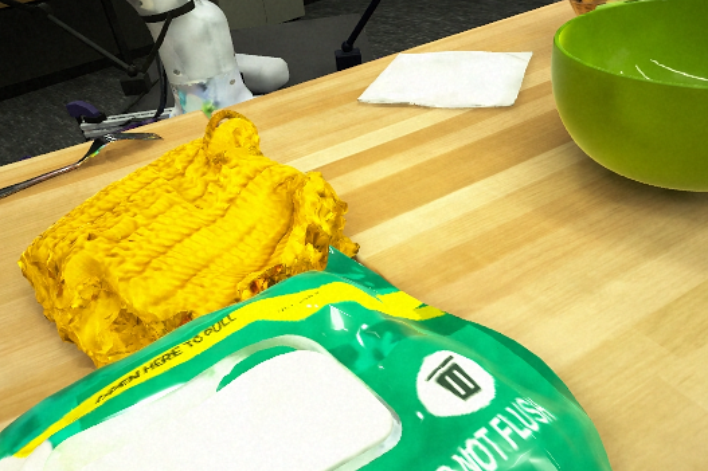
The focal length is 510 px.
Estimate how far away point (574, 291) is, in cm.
27.9
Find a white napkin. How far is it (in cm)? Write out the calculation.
Location: (485, 83)
Edge pixels: (376, 79), (522, 79)
Size in the image = 522 - 376 = 146 px
Real size ≈ 15.5 cm
Distance from the camera = focal length · real size / size in the image = 510 · 15.5 / 146 = 54.1 cm
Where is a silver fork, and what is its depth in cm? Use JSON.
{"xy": [3, 192], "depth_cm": 45.5}
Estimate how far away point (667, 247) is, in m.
0.297
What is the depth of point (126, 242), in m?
0.296
